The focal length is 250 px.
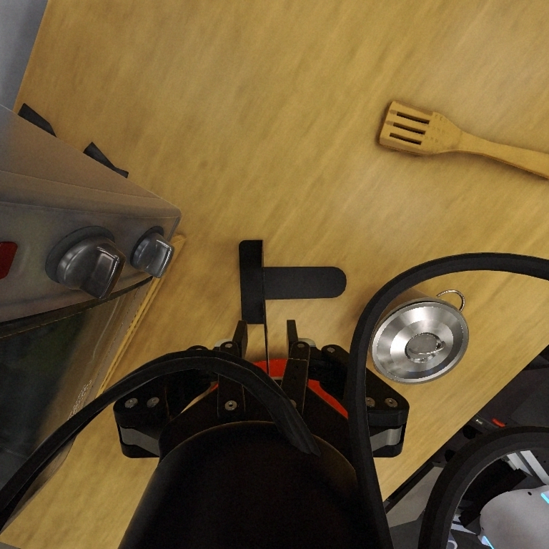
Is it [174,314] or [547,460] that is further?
[547,460]

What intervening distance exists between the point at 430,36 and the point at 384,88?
0.067 m

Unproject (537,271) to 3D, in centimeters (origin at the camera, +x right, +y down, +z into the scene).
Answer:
(7.3, -0.1, 6.9)

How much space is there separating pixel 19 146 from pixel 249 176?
0.203m

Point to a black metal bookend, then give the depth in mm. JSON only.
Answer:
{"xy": [302, 282], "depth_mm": 343}

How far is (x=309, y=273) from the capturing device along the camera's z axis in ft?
1.113

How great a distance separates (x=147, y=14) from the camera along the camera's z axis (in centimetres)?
26.1

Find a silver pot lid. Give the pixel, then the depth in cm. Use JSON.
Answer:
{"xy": [417, 337], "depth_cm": 30.1}

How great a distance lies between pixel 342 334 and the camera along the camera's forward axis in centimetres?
36.8

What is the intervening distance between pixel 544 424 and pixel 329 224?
2.205 ft

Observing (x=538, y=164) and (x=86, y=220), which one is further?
(x=538, y=164)

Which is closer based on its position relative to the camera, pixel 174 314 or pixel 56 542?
pixel 174 314

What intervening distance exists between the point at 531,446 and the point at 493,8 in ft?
1.378

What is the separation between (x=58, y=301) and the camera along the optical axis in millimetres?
156

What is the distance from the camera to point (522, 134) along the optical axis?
300mm

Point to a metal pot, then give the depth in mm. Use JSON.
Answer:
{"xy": [404, 299], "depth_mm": 306}

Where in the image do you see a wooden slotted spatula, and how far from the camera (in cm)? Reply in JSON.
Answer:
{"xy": [441, 134], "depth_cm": 28.5}

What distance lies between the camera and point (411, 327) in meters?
0.296

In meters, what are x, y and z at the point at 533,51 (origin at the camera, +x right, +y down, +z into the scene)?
(0.287, -0.247, 0.277)

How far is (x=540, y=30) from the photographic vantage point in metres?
0.272

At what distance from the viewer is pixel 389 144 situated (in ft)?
0.961
